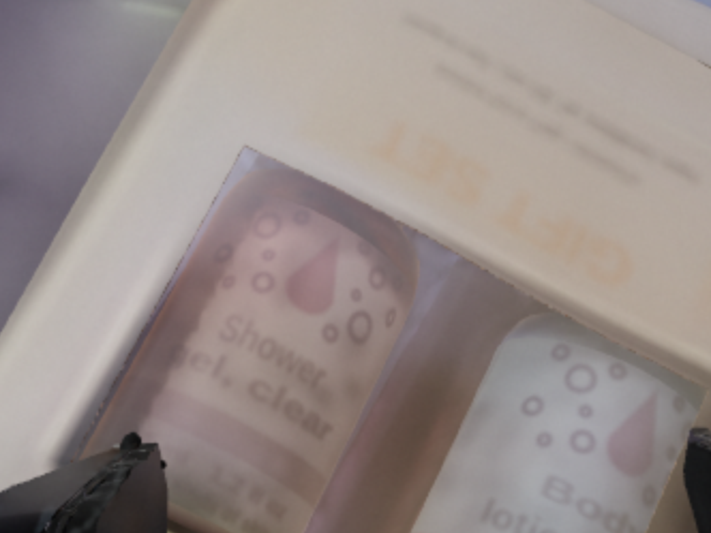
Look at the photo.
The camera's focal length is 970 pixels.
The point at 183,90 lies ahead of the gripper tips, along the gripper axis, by 3.3cm.
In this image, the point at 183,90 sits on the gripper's left.
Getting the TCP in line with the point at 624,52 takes 2.8cm to the right and 3.5cm up.
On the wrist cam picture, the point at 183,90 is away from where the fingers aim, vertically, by 3.1cm up.
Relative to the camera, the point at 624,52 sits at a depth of 12.1cm.
